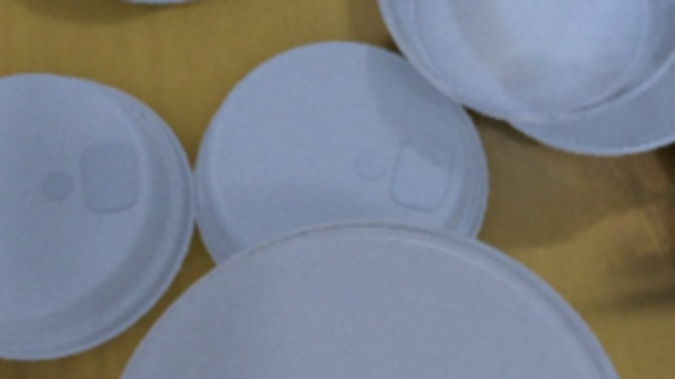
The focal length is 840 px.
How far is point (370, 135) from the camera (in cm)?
22.7
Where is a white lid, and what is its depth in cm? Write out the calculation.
Location: (74, 196)
Edges: (41, 73), (41, 358)
Span in the image = 358 - 73 = 285 px
Physical span ≈ 7.8 cm
Distance = focal length × physical span / span in the image = 840 × 7.8 / 285 = 23.0 cm
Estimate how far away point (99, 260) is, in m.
0.218
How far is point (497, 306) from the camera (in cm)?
11.9
